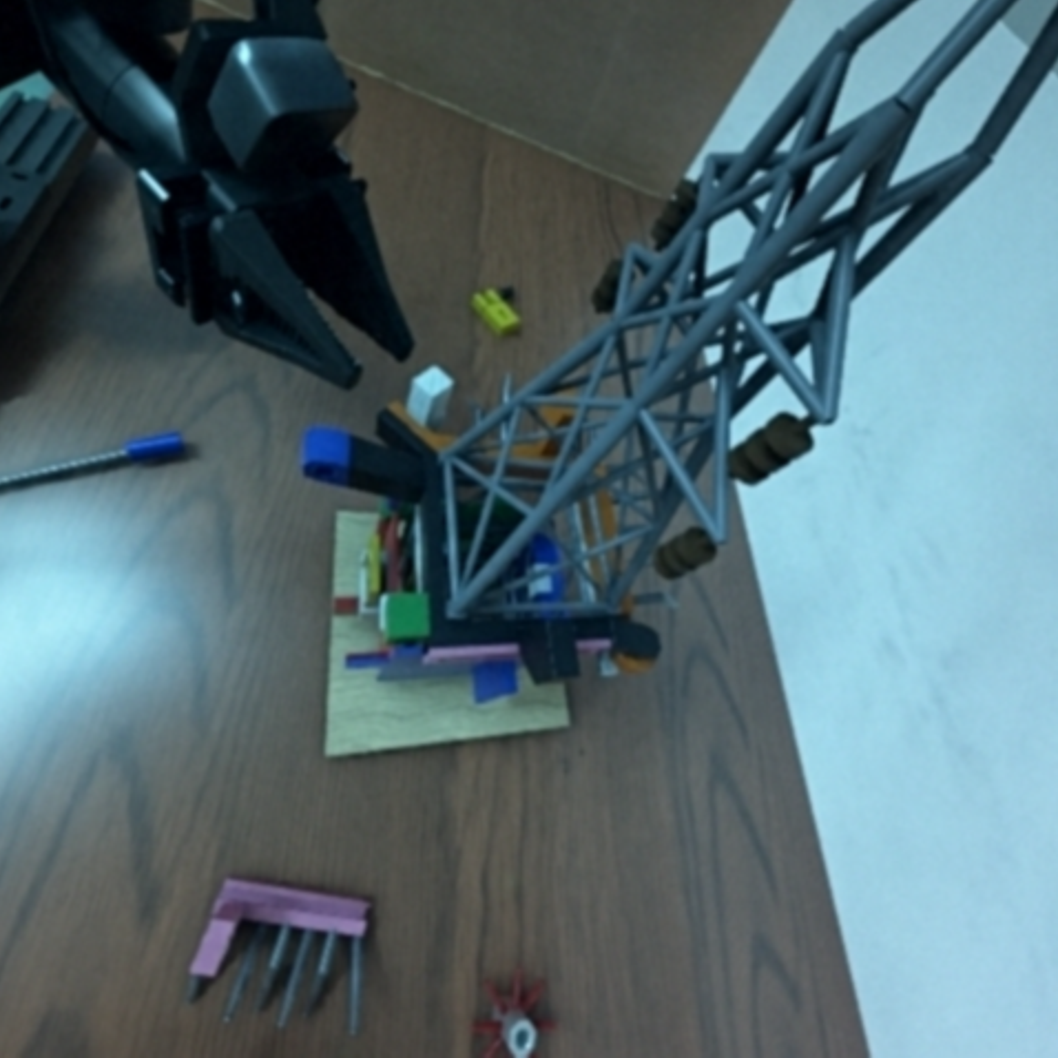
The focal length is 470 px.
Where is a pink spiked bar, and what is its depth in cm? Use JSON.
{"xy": [328, 915], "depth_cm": 29.8}
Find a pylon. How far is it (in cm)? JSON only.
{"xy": [696, 547], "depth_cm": 12.8}
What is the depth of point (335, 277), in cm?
26.3
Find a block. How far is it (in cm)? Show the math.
Position in the image: (428, 410)
Opposite edges: (419, 424), (438, 367)
Size in the image = √((438 - 419)² + (424 - 367)²) = 60 px
Real size ≈ 3.1 cm
Distance from the camera = focal length × real size / size in the image = 470 × 3.1 / 60 = 24.3 cm
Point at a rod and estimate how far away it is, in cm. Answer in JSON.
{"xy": [142, 450], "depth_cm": 37.1}
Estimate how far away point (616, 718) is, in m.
0.433
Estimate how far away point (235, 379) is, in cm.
43.9
